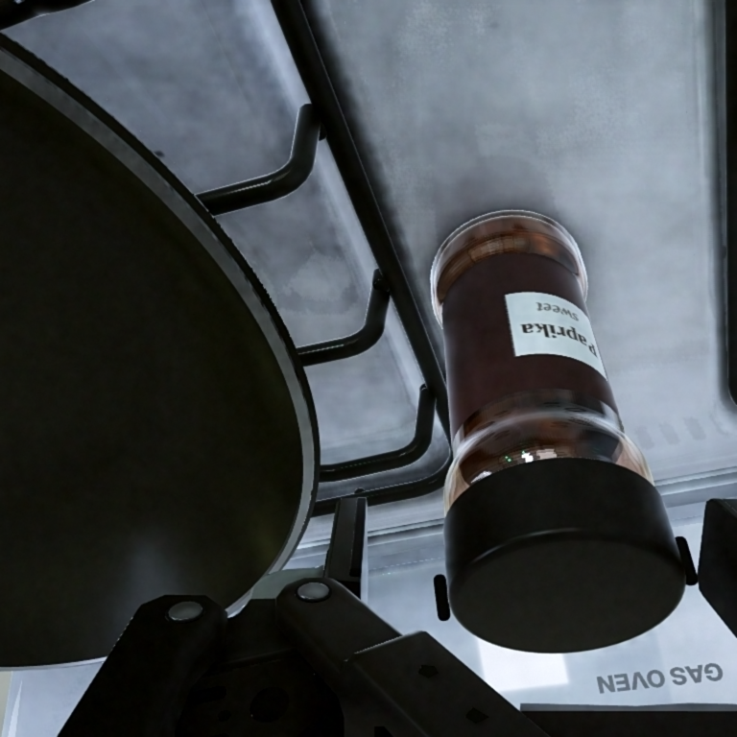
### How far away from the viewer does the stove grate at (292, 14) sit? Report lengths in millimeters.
approx. 190 mm

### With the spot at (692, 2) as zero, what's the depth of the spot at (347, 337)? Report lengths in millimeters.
approx. 48 mm

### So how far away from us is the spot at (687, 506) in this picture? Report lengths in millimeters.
approx. 314 mm

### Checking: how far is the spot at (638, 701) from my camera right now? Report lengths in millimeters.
approx. 281 mm

